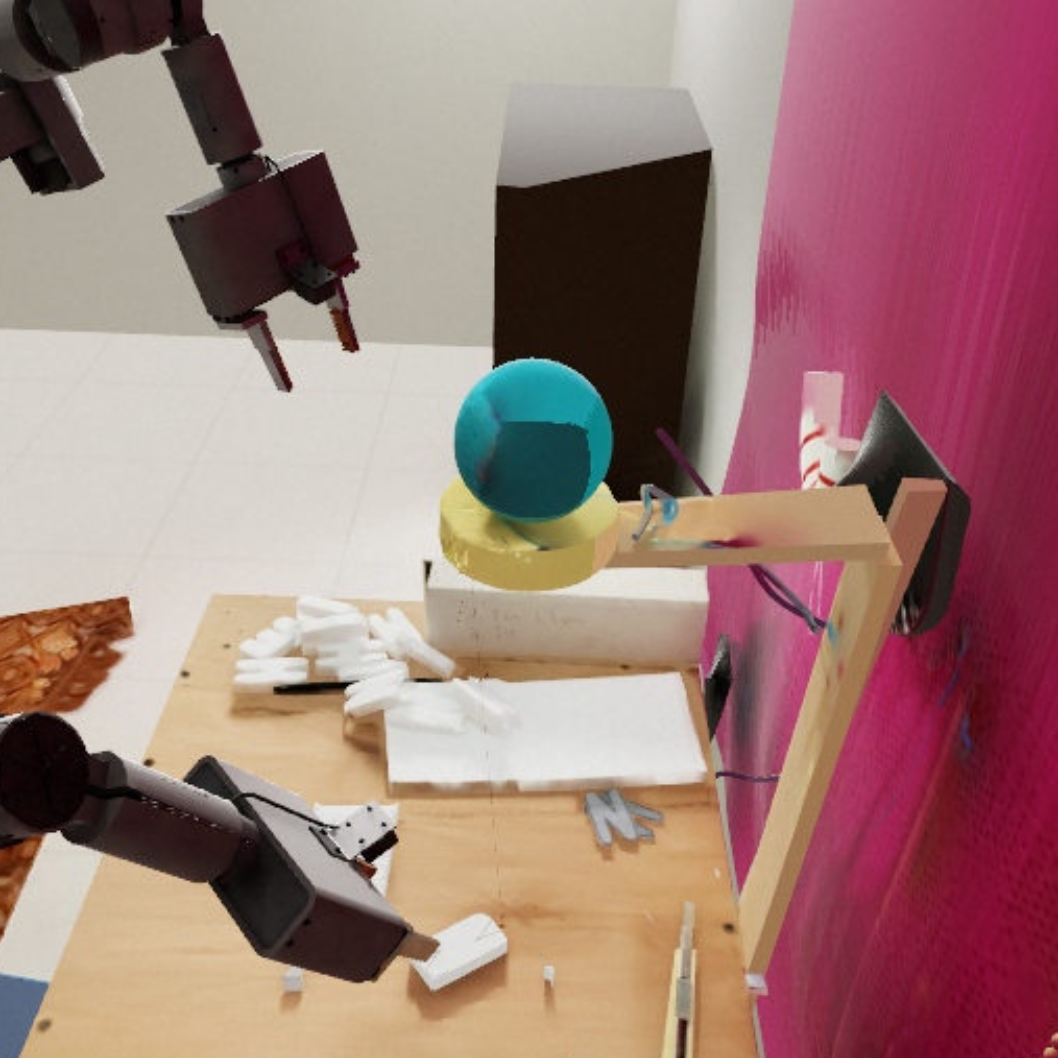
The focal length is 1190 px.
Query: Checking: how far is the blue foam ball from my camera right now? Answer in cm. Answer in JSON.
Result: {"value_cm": 58.5}
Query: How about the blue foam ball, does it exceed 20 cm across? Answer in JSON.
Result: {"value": false}
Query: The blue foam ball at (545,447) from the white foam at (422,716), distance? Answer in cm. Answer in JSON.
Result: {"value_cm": 47.7}
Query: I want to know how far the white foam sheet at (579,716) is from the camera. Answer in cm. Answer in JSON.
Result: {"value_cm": 104.3}
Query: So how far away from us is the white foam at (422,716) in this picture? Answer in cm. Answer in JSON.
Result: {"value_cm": 101.8}
